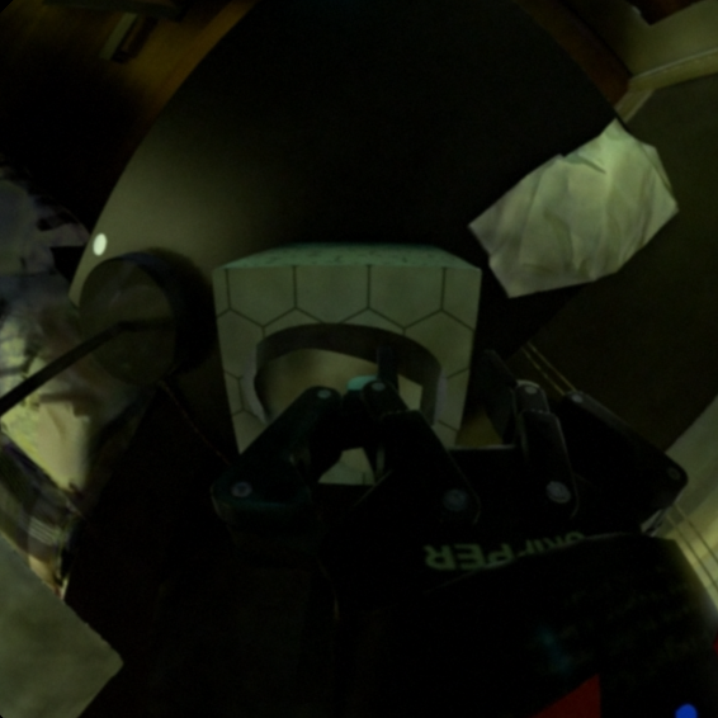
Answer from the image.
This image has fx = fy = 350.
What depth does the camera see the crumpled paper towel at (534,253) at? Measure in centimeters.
23.4 centimeters.
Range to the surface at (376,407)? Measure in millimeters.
Close to 108 millimeters.
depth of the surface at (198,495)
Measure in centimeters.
Around 129.7 centimeters.
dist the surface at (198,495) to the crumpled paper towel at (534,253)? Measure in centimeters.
Best guess: 149.1 centimeters.
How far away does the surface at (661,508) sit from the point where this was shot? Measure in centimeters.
The camera is 7.0 centimeters from the surface at (661,508).
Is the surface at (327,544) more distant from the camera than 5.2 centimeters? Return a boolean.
True
